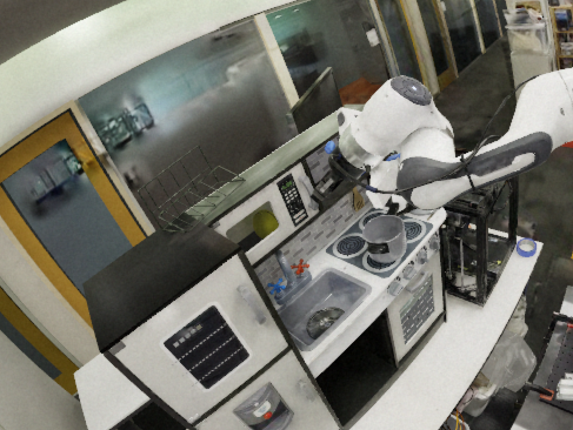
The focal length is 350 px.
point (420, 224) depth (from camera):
1035 mm.
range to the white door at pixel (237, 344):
647 mm.
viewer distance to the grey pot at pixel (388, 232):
1025 mm.
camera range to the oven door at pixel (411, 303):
1073 mm.
